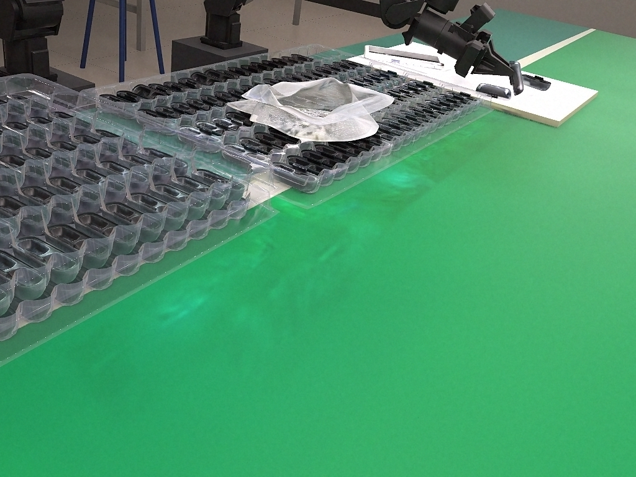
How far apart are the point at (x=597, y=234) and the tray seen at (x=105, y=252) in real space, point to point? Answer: 58 cm
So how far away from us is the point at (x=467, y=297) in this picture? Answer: 64 cm
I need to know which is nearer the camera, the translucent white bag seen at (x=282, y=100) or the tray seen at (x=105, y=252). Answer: The tray
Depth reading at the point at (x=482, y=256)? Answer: 72 cm
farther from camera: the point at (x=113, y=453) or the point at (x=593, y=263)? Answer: The point at (x=593, y=263)
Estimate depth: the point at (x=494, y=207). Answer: 84 cm
